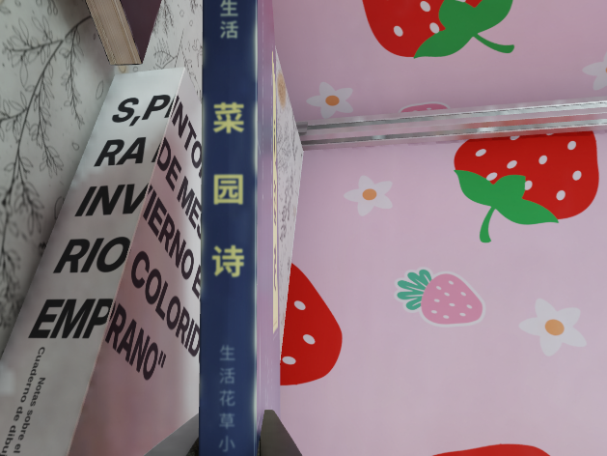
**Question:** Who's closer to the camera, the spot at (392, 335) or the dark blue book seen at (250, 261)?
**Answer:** The dark blue book seen at (250, 261)

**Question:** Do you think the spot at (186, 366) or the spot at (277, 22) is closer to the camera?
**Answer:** The spot at (186, 366)

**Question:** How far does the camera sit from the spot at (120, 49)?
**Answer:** 246 mm

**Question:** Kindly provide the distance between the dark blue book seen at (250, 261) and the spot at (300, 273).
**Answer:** 600 mm

